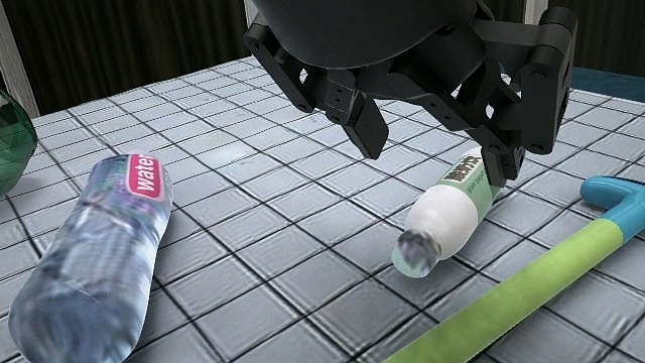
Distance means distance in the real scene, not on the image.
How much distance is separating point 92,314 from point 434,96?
175mm

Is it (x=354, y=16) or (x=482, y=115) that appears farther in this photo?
(x=482, y=115)

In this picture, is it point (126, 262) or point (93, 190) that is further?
point (93, 190)

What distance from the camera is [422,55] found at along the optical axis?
0.636ft

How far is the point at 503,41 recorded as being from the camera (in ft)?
0.59

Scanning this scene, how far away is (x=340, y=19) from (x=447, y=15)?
1.47 inches

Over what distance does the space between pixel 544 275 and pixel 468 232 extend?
2.02 inches

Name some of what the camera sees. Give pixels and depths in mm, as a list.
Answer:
- plastic water bottle [99,275]: 243 mm

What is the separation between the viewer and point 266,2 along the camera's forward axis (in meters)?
0.16

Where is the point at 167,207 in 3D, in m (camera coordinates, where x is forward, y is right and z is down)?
(0.346, -0.102, 0.017)

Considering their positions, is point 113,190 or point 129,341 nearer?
point 129,341

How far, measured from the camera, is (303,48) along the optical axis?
0.570 ft

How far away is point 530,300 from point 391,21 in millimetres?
167

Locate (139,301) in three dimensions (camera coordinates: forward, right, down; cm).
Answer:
(25.8, -9.0, 5.9)

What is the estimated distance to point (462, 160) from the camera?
0.35m

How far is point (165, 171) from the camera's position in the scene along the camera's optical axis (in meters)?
0.36

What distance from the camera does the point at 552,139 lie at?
204mm

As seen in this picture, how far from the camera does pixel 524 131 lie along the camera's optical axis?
0.21 m
